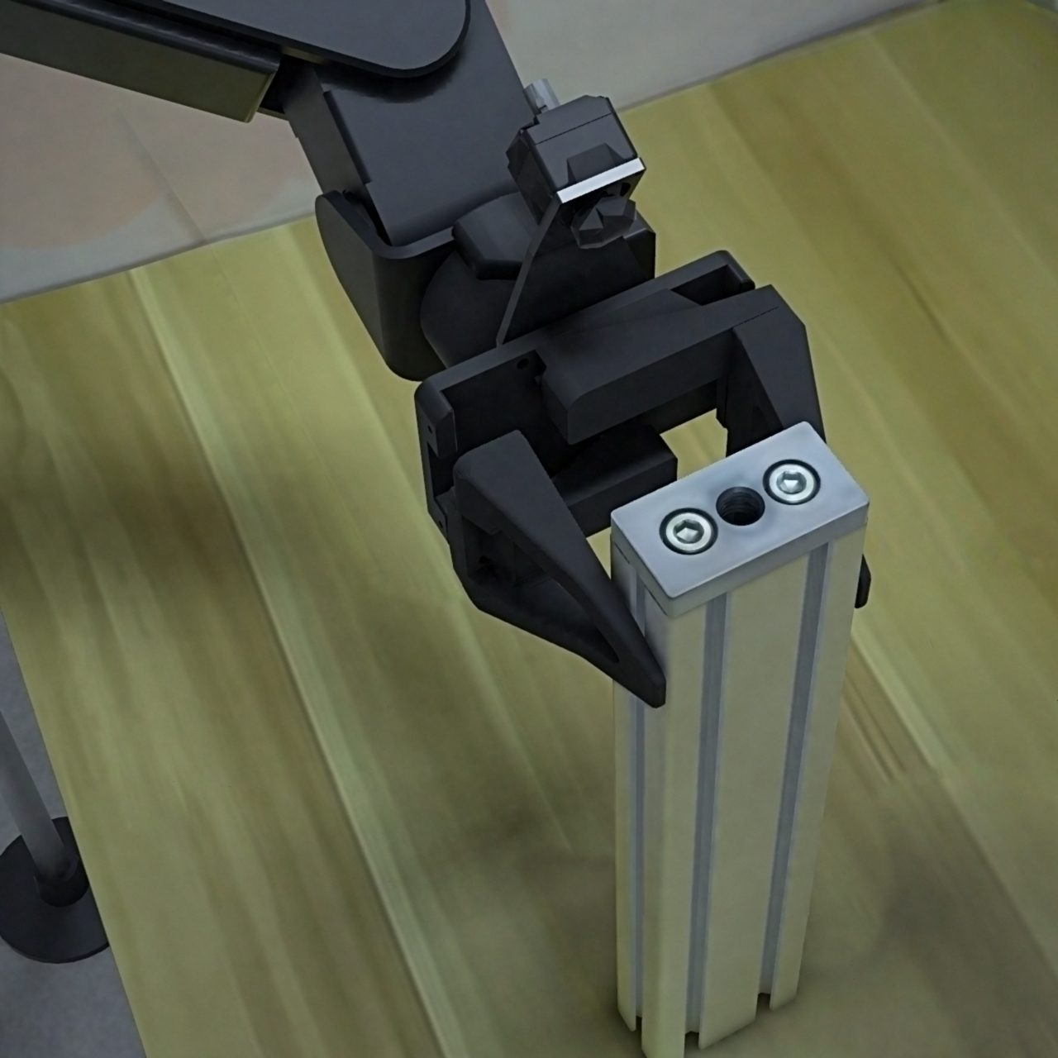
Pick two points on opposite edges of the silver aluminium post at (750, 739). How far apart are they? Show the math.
Real span ≈ 6.7 cm
Edge pixels: (613, 739), (834, 739)
Apparent span = 834 - 613 = 221 px
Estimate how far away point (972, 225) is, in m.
1.002
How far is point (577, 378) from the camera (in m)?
0.573
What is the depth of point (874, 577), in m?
0.891
